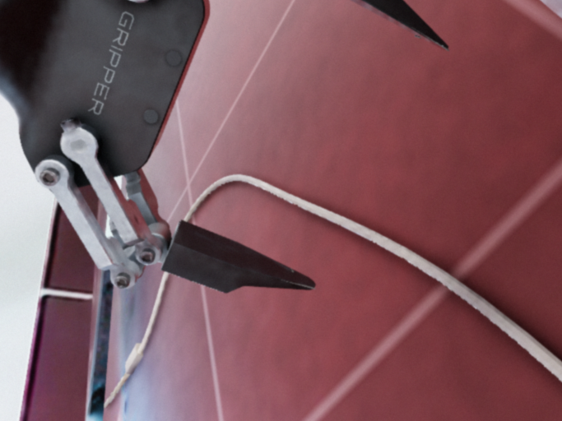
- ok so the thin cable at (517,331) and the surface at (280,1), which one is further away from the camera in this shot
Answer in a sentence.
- Comparing the thin cable at (517,331) with the surface at (280,1), the object at greater depth is the surface at (280,1).
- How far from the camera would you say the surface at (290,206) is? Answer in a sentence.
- The distance between the camera and the surface at (290,206) comes out to 44.5 centimeters.
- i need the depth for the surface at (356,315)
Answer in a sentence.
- In this image, the depth of the surface at (356,315) is roughly 33.3 centimeters.
